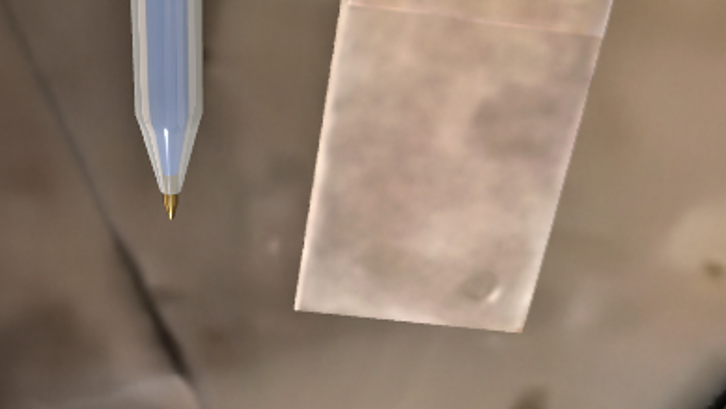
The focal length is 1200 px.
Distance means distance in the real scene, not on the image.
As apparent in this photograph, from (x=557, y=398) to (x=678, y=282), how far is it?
0.029 metres

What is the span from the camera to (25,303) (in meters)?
0.197

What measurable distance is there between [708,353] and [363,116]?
76 millimetres

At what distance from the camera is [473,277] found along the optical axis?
0.197 m

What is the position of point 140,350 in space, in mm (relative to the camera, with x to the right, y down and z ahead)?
(-38, 25, 202)

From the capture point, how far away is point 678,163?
7.56 inches

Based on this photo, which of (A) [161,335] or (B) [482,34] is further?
(A) [161,335]

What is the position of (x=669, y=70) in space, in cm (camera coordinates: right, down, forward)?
(4.6, -2.0, 18.4)

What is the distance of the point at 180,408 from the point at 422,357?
4.3cm

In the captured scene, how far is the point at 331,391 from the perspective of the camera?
20.9 cm

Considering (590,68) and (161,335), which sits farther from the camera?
(161,335)

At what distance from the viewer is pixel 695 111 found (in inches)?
7.40

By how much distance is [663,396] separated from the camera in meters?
0.213

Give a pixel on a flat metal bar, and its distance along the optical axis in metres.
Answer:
(433, 2), 0.174 metres

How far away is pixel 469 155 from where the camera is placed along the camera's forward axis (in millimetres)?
186

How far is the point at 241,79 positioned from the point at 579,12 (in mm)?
50

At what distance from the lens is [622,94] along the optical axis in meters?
0.186

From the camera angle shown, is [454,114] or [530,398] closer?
[454,114]
